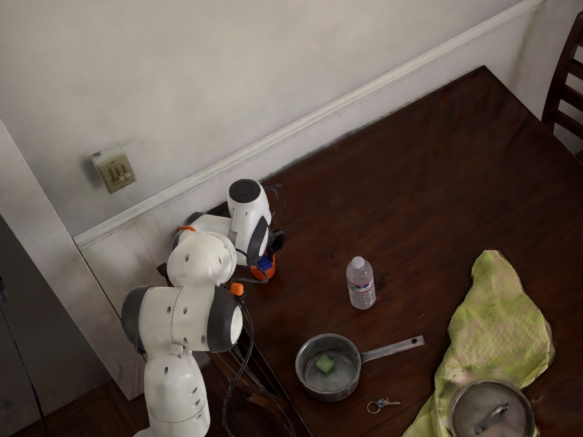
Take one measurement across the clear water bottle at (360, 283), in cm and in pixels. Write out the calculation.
Actual size ≈ 6.3 cm
Edges: (347, 286), (373, 282)
Apparent size = √((373 − 347)² + (286 − 282)²) = 26 px
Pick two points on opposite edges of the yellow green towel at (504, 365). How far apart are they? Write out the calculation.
Actual size ≈ 21.4 cm
Edges: (450, 343), (535, 378)
Apparent size = √((535 − 450)² + (378 − 343)²) = 92 px
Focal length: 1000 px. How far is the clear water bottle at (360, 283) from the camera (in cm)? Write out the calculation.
Distance from the camera = focal length × actual size ÷ apparent size = 1000 × 6.3 ÷ 26 = 242.3 cm
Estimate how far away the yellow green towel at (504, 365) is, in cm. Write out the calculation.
Distance from the camera = focal length × actual size ÷ apparent size = 1000 × 21.4 ÷ 92 = 232.6 cm
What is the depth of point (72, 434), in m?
3.256
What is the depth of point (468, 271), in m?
2.533
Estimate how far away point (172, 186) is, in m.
2.589
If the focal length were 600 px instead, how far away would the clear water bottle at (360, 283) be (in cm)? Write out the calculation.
Distance from the camera = focal length × actual size ÷ apparent size = 600 × 6.3 ÷ 26 = 145.4 cm
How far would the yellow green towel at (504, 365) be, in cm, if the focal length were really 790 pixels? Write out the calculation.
Distance from the camera = focal length × actual size ÷ apparent size = 790 × 21.4 ÷ 92 = 183.8 cm
